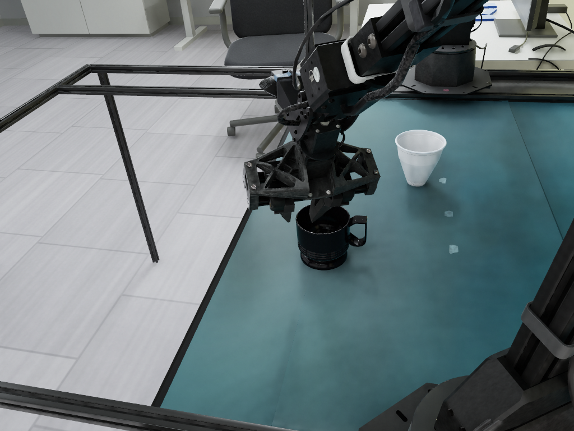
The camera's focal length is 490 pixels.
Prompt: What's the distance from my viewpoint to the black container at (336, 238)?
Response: The black container at (336, 238) lies at roughly 64.2 centimeters from the camera.

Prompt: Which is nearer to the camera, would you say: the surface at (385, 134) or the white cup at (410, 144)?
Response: Looking at the surface at (385, 134) and the white cup at (410, 144), what sits nearer the lens is the white cup at (410, 144).

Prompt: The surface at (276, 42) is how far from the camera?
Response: The surface at (276, 42) has a depth from the camera of 242.3 centimeters.

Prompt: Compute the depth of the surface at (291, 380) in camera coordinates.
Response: The distance from the camera to the surface at (291, 380) is 53.4 centimeters.

